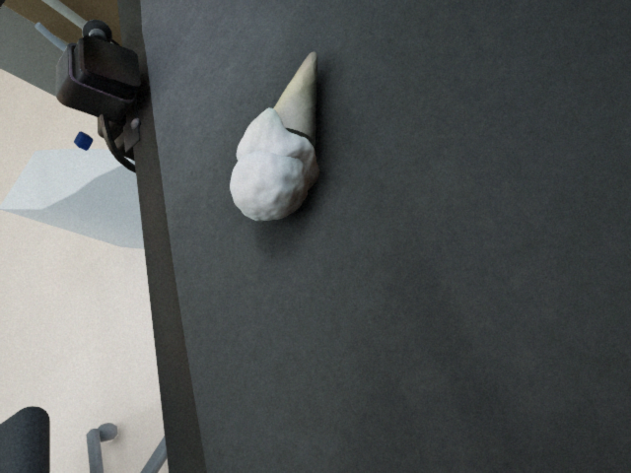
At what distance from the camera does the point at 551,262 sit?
18.4 centimetres

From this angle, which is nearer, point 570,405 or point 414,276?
point 570,405

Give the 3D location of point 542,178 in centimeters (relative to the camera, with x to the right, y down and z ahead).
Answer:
(8.5, -2.1, 19.4)

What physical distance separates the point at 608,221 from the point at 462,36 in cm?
10.8

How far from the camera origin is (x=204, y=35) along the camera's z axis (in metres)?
0.372

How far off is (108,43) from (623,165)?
35.5 cm

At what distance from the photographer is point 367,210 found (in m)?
0.239

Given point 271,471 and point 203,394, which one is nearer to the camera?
point 271,471

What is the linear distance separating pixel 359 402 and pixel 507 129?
0.126 m

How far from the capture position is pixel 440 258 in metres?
0.210

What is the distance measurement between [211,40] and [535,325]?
29.0 centimetres

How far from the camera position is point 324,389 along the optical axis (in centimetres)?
22.5

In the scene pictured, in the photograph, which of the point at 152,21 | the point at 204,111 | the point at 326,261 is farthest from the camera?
the point at 152,21

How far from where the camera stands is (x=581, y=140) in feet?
0.623

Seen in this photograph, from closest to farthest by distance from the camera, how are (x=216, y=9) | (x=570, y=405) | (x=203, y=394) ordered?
(x=570, y=405) → (x=203, y=394) → (x=216, y=9)

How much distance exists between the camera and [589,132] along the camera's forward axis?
189 millimetres

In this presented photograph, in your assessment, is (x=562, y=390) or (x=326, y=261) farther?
(x=326, y=261)

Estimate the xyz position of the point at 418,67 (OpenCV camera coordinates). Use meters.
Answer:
(0.049, -0.080, 0.246)

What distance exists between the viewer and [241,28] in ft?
1.136

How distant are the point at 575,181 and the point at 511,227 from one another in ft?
0.088

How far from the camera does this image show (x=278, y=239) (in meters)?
0.268

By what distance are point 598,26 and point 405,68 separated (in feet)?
0.271

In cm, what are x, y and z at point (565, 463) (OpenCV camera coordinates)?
(7.8, 7.1, 16.4)
